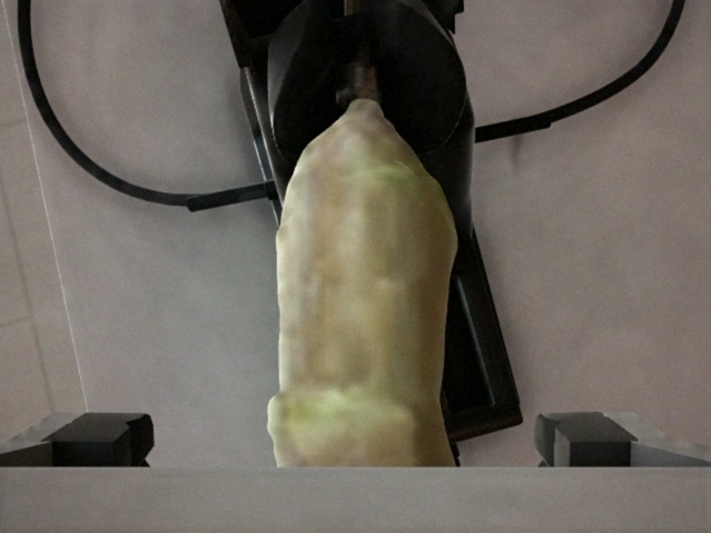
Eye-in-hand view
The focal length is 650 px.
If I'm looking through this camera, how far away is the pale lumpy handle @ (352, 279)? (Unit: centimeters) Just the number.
12.8
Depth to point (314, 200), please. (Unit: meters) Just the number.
0.137
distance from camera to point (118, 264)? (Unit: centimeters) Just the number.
25.7
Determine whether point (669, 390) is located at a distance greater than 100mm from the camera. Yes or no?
Yes.
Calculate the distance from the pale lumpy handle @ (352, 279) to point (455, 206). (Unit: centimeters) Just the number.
8.7
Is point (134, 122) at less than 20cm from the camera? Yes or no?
No.
